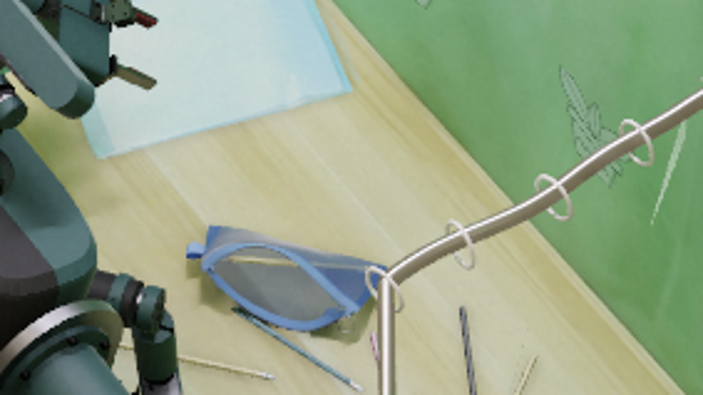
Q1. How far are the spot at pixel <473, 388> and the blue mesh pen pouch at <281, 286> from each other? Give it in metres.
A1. roughly 0.26 m

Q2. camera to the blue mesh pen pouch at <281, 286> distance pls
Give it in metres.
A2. roughly 3.80 m

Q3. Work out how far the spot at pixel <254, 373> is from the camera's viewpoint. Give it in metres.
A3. roughly 3.73 m

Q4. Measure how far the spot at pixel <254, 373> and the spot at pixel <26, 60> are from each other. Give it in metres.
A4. roughly 0.73 m

